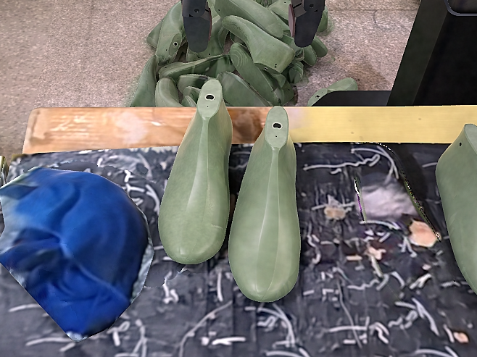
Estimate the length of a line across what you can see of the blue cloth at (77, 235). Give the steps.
Actual span ≈ 16.2 cm
Opposite edges: (23, 286), (125, 191)
Apparent span = √((125 - 23)² + (286 - 191)²) = 139 px
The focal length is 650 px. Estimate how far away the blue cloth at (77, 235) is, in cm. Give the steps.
Depth = focal length × actual span / apparent span = 650 × 16.2 / 139 = 75.8 cm
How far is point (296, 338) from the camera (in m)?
0.721
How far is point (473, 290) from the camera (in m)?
0.756
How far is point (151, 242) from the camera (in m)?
0.785
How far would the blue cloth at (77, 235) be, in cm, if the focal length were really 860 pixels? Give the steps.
Depth = focal length × actual span / apparent span = 860 × 16.2 / 139 = 100.2 cm
